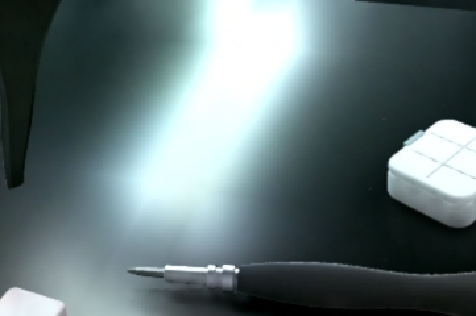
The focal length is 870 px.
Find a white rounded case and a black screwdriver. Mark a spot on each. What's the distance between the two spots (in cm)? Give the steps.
White rounded case: pixel (458, 192), depth ~ 38.3 cm
Black screwdriver: pixel (422, 292), depth ~ 33.9 cm
Offset across the image ~ 4.1 cm
Depth offset = 38.3 - 33.9 = 4.4 cm
Total distance = sqrt(offset across the image**2 + depth offset**2) = sqrt(4.1**2 + 4.4**2) = 6.0 cm
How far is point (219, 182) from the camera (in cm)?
43.3
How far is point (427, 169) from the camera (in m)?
0.399
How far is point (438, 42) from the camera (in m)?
0.534
